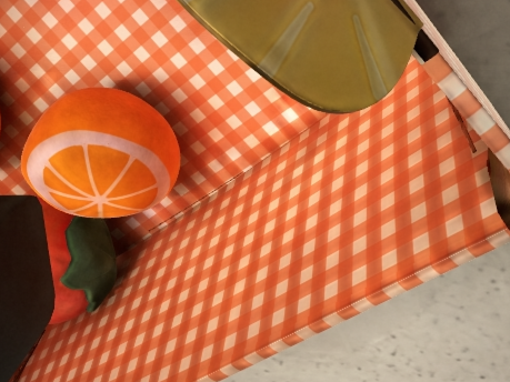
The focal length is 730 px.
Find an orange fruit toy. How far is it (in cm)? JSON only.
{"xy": [81, 148], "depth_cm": 25.0}
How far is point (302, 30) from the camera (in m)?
0.136
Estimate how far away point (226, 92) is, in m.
0.276
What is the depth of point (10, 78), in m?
0.293
